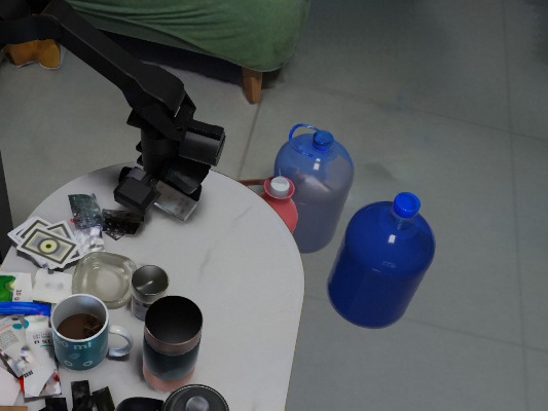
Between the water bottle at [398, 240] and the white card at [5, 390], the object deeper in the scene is the water bottle.
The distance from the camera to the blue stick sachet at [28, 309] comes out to 1.18 m.
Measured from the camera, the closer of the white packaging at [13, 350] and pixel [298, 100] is the white packaging at [13, 350].
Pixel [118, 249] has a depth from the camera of 1.29 m.
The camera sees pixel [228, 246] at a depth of 1.33 m.
